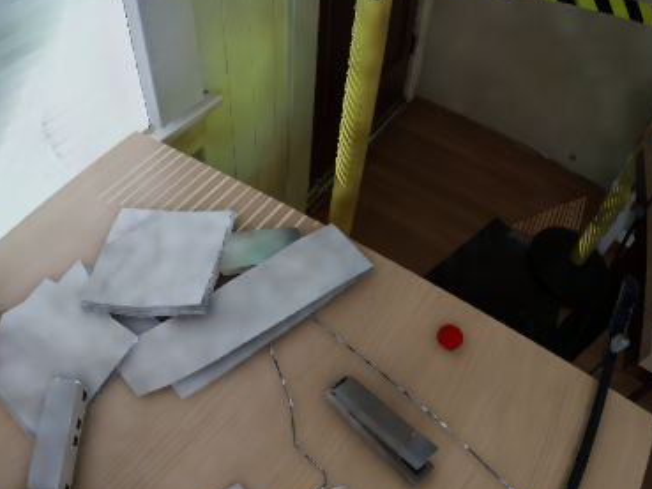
the white napkin at pixel <50, 313> camera distance	48.8 centimeters.
the folded white napkins at pixel <135, 274> distance from viewpoint	53.5 centimeters.
camera depth of the yellow barrier post at pixel <364, 60>	83.0 centimeters.
pixel <439, 53> camera distance	195.2 centimeters.
real distance pixel <156, 115> to the white napkin at pixel <50, 313>	42.2 centimeters.
pixel <55, 210> distance from lens	60.8 centimeters.
range to pixel <156, 115>	76.9 centimeters.
